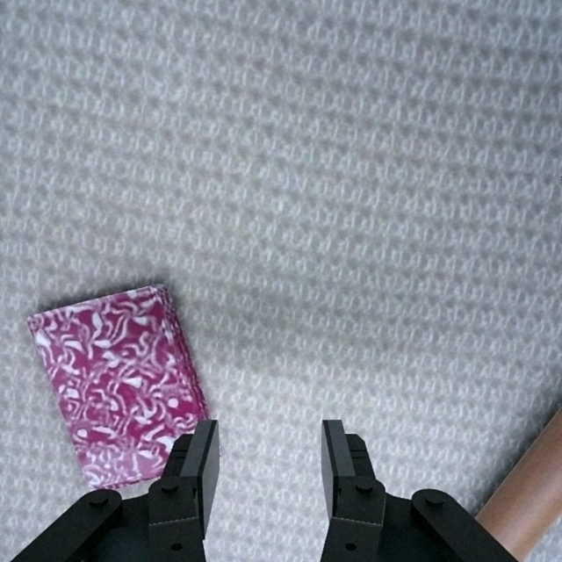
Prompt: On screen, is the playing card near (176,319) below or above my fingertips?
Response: above

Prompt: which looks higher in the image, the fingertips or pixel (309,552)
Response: the fingertips

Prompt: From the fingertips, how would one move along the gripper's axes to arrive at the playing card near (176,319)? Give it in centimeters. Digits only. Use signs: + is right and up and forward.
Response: (-4, 3, 5)

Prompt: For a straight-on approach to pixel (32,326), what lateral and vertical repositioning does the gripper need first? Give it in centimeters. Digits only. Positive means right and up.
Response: (-10, 3)

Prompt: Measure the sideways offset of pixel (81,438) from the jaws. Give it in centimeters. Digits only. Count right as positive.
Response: -9

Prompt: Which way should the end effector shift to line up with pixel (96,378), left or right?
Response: left

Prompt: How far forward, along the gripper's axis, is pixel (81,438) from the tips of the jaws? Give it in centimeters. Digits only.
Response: 5

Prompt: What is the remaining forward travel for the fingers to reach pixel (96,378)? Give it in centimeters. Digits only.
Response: 5

